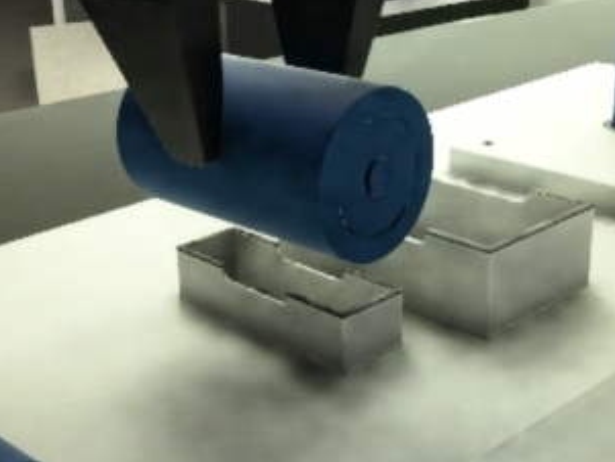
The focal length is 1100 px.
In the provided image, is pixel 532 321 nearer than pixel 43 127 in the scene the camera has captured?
Yes

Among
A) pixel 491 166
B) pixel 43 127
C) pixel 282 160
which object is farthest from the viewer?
pixel 43 127

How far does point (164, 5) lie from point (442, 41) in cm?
39.0

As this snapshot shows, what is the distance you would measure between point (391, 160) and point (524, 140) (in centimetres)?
14.9

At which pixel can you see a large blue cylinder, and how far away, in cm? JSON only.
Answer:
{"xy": [372, 174], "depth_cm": 19.9}

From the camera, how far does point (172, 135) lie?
0.205m

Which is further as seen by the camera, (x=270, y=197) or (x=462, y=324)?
(x=462, y=324)

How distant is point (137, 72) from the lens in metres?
0.201

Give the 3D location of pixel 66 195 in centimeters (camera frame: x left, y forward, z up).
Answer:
(7.8, 35.1, 1.2)

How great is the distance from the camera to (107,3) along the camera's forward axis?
0.195 m

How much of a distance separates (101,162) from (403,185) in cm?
19.8

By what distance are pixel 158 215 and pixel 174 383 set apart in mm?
100

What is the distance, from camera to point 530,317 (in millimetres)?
245

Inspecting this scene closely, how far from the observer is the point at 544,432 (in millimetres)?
176

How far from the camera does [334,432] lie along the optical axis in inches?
7.97

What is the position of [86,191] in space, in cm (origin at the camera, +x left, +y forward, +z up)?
(7.2, 35.5, 1.3)

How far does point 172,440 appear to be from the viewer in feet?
0.658

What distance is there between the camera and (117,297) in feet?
0.855
